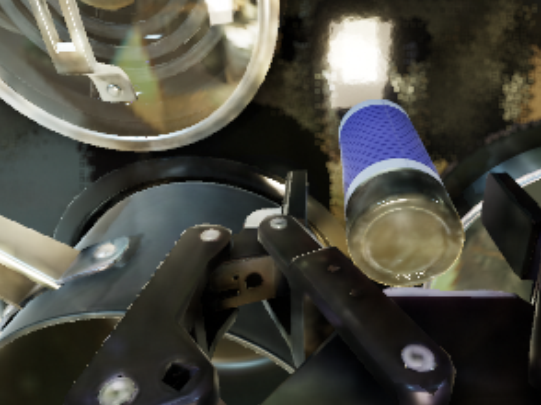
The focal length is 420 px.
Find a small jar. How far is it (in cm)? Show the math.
Position in the image: (381, 140)
Edge pixels: (340, 158), (421, 142)
Apparent size = √((421 − 340)² + (158 − 142)²) = 83 px
Actual size ≈ 4.0 cm
Depth = focal length × actual size / apparent size = 420 × 4.0 / 83 = 20.2 cm
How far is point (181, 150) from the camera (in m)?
0.266
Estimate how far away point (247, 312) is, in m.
0.177
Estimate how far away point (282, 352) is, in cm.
17.2
